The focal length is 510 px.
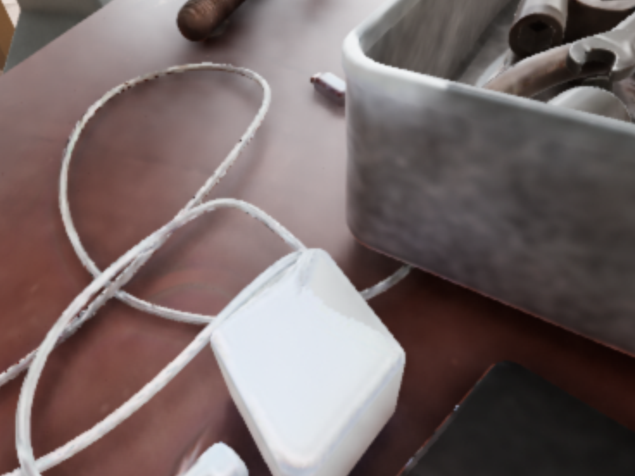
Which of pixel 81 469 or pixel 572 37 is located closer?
pixel 81 469

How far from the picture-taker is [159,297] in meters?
0.148

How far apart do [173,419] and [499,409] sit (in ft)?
0.250

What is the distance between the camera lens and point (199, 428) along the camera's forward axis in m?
0.122

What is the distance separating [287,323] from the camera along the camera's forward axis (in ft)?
0.357

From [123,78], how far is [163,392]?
0.159m

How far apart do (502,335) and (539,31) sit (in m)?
0.123

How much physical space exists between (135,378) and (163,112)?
12.1 cm

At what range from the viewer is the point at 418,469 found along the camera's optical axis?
104 millimetres

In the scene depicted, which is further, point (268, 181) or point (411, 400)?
point (268, 181)

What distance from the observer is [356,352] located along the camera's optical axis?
10.4cm

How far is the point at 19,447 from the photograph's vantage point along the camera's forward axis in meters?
0.102

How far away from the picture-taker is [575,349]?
0.136 m

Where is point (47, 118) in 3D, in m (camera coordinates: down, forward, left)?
(-0.051, 0.210, 0.115)

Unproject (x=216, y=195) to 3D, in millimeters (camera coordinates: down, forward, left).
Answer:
(-15, 177, 36)

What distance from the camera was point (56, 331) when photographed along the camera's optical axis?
0.415 feet

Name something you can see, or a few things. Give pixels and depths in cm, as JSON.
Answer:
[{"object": "small silver-grey spanner", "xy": [601, 47], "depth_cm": 16.5}, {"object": "white charger", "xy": [290, 364], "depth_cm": 10.2}, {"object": "socket", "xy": [540, 6], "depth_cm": 18.3}]

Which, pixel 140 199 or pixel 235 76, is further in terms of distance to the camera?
pixel 235 76
